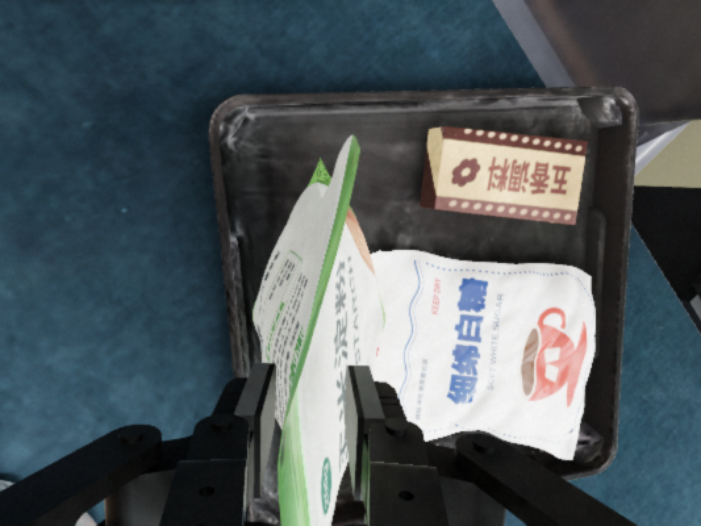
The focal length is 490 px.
<question>What's the depth of the seasoning box located at (x=522, y=176) in this frame in centimeters?</question>
<answer>32.8</answer>
<question>Distance of the point at (x=463, y=524) from the lens in centimeters?</question>
<answer>10.4</answer>
<question>Who's farther from the camera here, the point at (x=236, y=207) or the point at (x=562, y=234)?</question>
<answer>point at (x=562, y=234)</answer>
<question>farther from camera: the point at (x=253, y=326) than the point at (x=681, y=226)? Return a boolean.</question>
<answer>False</answer>
